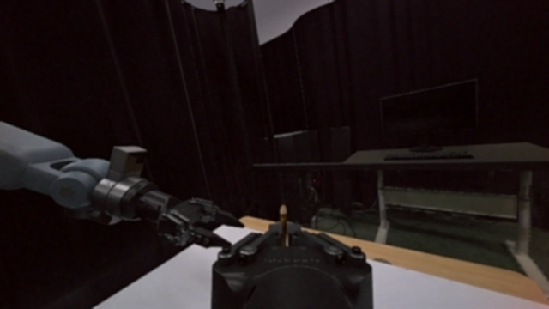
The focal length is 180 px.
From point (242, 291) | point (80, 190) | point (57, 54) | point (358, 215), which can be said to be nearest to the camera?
point (242, 291)

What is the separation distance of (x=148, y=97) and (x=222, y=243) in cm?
143.9

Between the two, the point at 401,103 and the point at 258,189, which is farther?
the point at 258,189

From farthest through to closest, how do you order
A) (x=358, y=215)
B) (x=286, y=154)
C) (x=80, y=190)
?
(x=358, y=215) → (x=286, y=154) → (x=80, y=190)

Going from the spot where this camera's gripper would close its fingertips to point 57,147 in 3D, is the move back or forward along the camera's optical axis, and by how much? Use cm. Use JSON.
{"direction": "forward", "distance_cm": 12.6}

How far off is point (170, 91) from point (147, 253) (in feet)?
3.985

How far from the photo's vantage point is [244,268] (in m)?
0.102

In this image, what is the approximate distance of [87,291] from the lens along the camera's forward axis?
108.1cm

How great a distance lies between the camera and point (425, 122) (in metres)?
1.315

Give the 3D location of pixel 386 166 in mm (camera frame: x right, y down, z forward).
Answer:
(643, 71, 1045)

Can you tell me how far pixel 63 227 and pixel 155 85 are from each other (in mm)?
1026

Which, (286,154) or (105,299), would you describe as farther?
(286,154)

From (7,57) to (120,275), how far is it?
4.369 feet

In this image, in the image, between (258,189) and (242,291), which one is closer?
(242,291)

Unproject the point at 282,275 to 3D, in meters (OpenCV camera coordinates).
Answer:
(0.003, 0.051, 0.076)

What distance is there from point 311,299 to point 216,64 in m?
2.043

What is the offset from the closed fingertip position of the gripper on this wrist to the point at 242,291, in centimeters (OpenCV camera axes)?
(-2.5, -1.8, -13.4)

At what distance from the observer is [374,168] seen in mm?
1085

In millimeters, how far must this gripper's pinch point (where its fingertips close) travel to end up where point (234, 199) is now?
1807

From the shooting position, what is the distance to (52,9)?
1025 millimetres

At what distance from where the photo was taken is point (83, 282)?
1.078m

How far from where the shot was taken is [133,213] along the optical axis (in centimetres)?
30.8

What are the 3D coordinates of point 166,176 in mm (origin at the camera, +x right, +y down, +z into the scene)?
(-826, 168, 1395)

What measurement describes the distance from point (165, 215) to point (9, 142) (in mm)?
285

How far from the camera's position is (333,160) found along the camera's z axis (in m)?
2.064

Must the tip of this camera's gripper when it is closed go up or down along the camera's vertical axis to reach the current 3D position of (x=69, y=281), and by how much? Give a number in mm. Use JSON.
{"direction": "down", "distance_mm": 650}

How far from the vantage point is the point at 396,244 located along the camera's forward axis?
1.420 meters
